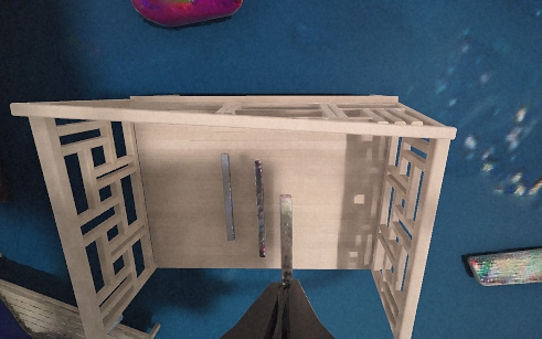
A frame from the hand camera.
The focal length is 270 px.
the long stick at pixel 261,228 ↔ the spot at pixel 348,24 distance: 0.137 m.
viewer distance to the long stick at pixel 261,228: 0.152 m.
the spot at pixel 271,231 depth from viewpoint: 0.157 m.
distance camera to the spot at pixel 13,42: 0.195 m.
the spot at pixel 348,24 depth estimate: 0.164 m.
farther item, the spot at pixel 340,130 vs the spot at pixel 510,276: The spot at pixel 510,276.
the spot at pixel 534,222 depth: 0.186 m.
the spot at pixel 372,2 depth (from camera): 0.158 m.
